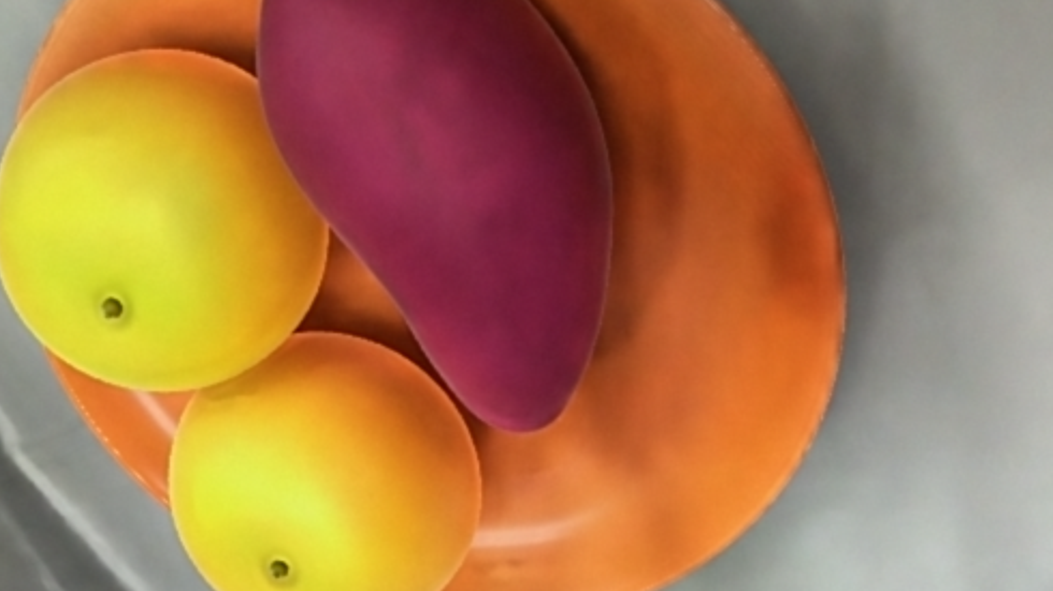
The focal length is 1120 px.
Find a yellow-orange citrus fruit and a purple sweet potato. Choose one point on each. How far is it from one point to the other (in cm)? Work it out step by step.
Yellow-orange citrus fruit: pixel (106, 183), depth: about 18.3 cm
Purple sweet potato: pixel (484, 220), depth: about 18.6 cm
Gap across the image: about 7.2 cm
Depth gap = 18.6 - 18.3 = 0.3 cm
Total distance = sqrt(gap across the image^2 + depth gap^2) = sqrt(7.2^2 + 0.3^2) = 7.2 cm
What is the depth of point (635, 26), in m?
0.212
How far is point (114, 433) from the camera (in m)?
0.274
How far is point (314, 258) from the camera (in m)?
0.218
